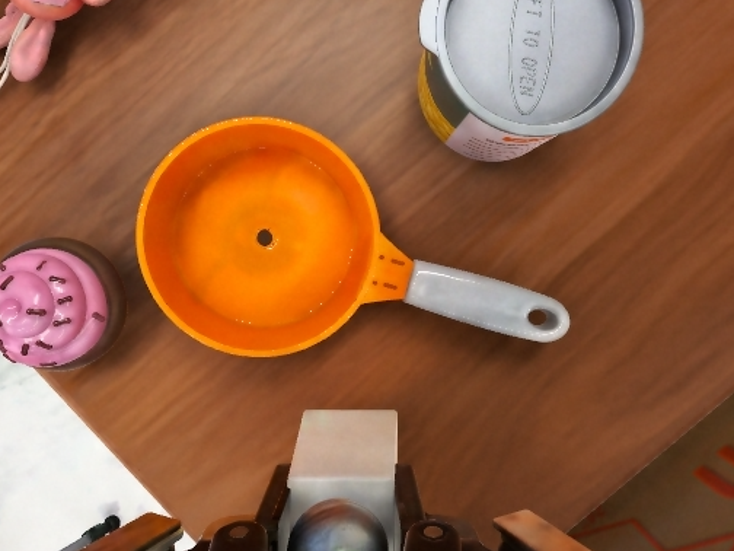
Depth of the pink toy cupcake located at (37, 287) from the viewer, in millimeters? About 177 mm.
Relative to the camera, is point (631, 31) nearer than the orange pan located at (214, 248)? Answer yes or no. Yes.
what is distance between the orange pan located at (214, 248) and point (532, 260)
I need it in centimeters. About 13.5 cm.
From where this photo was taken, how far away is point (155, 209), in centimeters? Point (155, 209) sits about 19.7 cm away.
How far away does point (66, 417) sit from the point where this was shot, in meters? 0.991 m, roughly.
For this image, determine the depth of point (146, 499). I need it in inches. 39.4 in.
